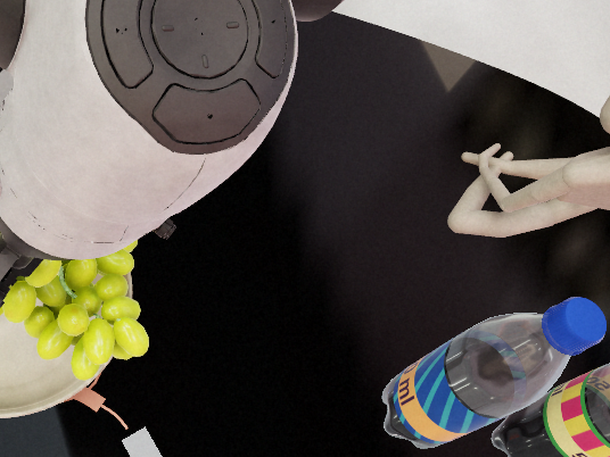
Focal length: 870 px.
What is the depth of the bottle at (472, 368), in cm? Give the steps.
Actual size: about 6.2 cm
Edge pixels: (454, 336), (501, 418)
Size in the image = sqrt((501 - 454)^2 + (418 - 336)^2) = 95 px
Distance = focal length * actual size / size in the image = 870 * 6.2 / 95 = 56.8 cm
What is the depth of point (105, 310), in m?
0.56
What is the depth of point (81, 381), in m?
0.62
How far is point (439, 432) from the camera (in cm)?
63.6
